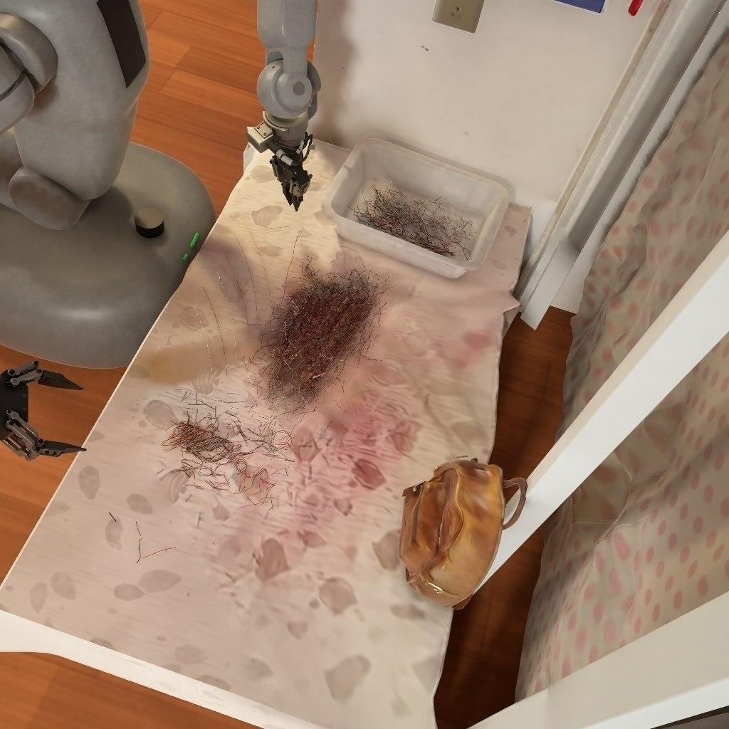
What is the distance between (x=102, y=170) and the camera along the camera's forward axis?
137.0cm

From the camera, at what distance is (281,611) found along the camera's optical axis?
1.136 m

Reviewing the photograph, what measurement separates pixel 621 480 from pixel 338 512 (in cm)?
46.1

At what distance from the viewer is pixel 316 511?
1.232 metres

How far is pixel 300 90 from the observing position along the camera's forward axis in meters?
1.221

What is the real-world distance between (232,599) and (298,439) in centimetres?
29.7

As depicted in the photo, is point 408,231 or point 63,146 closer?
point 63,146

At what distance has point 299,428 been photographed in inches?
51.62

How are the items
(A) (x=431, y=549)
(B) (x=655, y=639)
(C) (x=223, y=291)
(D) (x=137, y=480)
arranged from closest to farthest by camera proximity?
(B) (x=655, y=639)
(A) (x=431, y=549)
(D) (x=137, y=480)
(C) (x=223, y=291)

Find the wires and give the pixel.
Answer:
[387, 231]

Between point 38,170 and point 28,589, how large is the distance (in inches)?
30.22

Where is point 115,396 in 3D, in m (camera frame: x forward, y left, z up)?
(1.294, 0.442, -0.058)

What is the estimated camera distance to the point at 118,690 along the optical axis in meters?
1.318

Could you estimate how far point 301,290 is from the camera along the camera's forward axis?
4.857 feet

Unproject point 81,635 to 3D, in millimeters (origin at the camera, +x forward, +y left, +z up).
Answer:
(1077, 418, -401)

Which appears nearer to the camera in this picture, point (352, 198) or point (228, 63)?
point (352, 198)

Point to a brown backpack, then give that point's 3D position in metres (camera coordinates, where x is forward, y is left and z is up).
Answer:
(458, 509), at (1.071, -0.138, -0.213)

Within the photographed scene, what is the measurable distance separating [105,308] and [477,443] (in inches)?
30.86

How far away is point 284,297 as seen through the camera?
1465 mm
